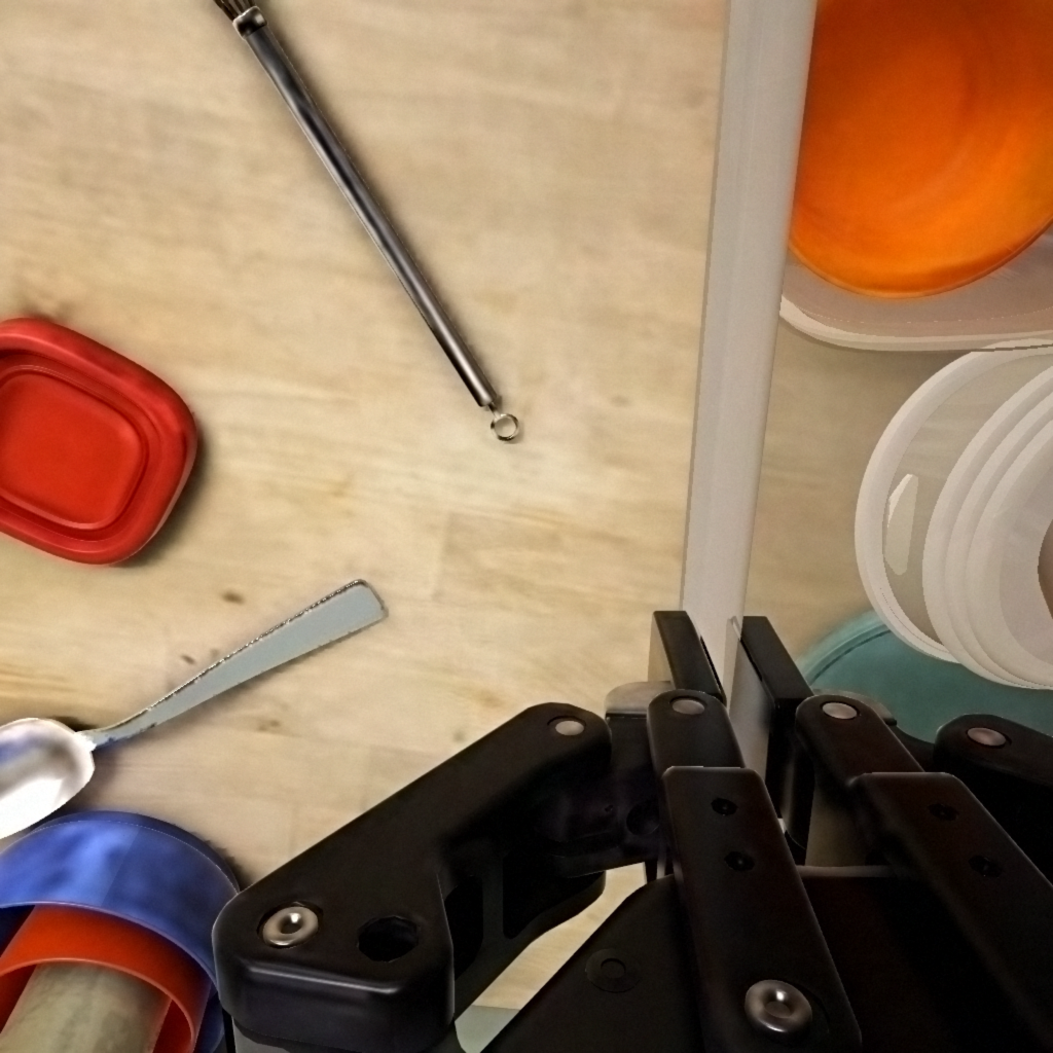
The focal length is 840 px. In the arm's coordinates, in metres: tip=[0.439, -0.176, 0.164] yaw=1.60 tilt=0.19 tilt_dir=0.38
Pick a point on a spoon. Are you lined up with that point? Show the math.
Spoon: pixel (64, 762)
Spot straight below the gripper: (632, 459)
Error right in the picture: about -0.201 m
Error up in the picture: about -0.114 m
Picture right, in the arm's axes = (cos(yaw), sin(yaw)) = (cos(1.60), sin(1.60)) = (-0.029, 1.000)
Picture up, in the arm's axes = (-sin(yaw), cos(yaw)) = (-1.000, -0.029)
Move = error right * picture right + error up * picture up = -0.201 * (-0.029, 1.000) + (-0.114) * (-1.000, -0.029) = (0.120, -0.198) m
Target = tip + move = (0.439, -0.176) + (0.120, -0.198) = (0.559, -0.374) m
Length of the move = sqrt(0.120^2 + (-0.198)^2) = 0.232 m
Lined up (within 0.02 m)? 0.232 >= 0.02, so no
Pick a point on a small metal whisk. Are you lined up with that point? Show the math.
Small metal whisk: pixel (264, 52)
Spot straight below the gripper: (632, 459)
Error right in the picture: about -0.095 m
Error up in the picture: about 0.110 m
Picture right, in the arm's axes = (cos(yaw), sin(yaw)) = (cos(1.60), sin(1.60)) = (-0.029, 1.000)
Picture up, in the arm's axes = (-sin(yaw), cos(yaw)) = (-1.000, -0.029)
Move = error right * picture right + error up * picture up = -0.095 * (-0.029, 1.000) + 0.110 * (-1.000, -0.029) = (-0.107, -0.098) m
Target = tip + move = (0.439, -0.176) + (-0.107, -0.098) = (0.332, -0.274) m
Length of the move = sqrt((-0.107)^2 + (-0.098)^2) = 0.145 m
Lined up (within 0.02 m)? 0.145 >= 0.02, so no
